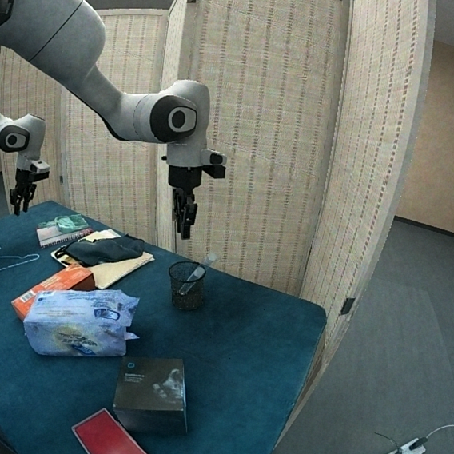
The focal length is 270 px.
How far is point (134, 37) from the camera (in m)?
0.934
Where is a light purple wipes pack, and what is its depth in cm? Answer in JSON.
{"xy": [102, 314], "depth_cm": 44.0}
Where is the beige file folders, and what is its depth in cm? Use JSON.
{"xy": [101, 279], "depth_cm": 67.2}
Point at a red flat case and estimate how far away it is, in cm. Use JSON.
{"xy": [93, 428], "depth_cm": 30.7}
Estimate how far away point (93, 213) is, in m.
1.240
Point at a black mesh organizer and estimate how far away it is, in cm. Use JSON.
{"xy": [184, 288], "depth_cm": 60.6}
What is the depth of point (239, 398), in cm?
43.5
